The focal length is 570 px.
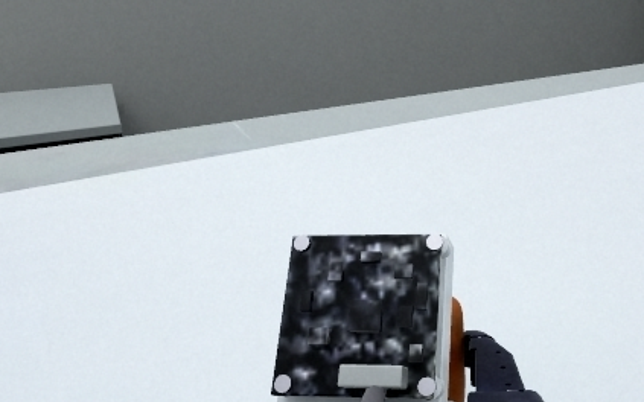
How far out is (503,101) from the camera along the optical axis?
0.766m

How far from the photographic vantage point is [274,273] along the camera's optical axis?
1.218ft

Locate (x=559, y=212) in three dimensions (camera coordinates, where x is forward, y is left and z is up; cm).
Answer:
(40.3, -18.1, -0.9)

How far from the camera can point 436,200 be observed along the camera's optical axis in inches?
17.81

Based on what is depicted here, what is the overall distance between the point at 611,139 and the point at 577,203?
196mm

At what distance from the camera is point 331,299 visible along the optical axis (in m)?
0.117

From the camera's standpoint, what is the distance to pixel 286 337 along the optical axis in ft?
0.387

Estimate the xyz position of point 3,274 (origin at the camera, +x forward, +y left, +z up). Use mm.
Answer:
(417, 184, -47)

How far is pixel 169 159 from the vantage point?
626 millimetres

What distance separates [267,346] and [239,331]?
2.3 centimetres

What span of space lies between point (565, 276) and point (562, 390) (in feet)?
0.339

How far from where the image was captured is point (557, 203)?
419mm

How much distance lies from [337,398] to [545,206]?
1.146ft

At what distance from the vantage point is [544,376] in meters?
0.241

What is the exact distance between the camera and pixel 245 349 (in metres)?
0.300

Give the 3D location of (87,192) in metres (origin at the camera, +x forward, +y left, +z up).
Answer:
(0.550, 0.183, 0.005)
